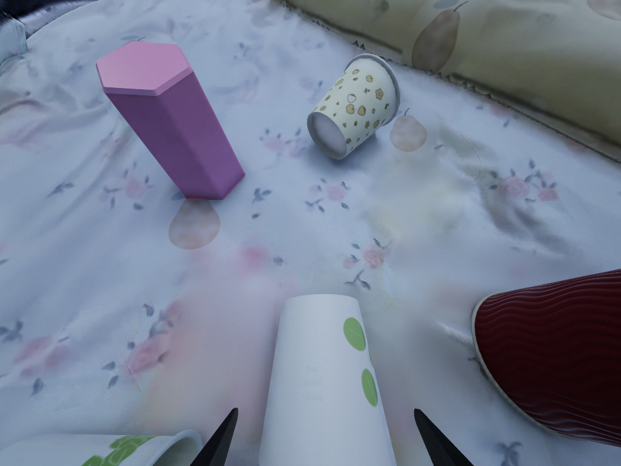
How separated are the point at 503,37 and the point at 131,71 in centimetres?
34.3

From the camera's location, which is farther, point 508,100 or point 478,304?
point 508,100

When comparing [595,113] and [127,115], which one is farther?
[595,113]

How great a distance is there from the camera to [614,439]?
93 mm

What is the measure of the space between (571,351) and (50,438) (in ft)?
0.870

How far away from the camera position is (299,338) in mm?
100

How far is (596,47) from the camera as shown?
18.1 centimetres

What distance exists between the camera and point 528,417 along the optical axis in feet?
0.398

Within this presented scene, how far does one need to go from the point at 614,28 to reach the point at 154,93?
15.17 inches

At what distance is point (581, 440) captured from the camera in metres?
0.116

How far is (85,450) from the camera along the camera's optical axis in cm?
9.2

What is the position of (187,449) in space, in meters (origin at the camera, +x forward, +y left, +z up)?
(0.114, 0.072, -0.126)

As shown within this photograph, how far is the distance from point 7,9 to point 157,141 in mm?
421

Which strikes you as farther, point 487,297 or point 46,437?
point 487,297

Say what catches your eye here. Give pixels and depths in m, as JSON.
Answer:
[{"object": "cream printed paper cup", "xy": [336, 120], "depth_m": 0.170}, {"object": "pink hexagonal container", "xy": [180, 147], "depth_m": 0.139}]

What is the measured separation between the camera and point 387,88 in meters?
0.177

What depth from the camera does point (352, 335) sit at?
10.2cm

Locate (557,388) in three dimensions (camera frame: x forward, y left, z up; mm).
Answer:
(101, -127, -80)
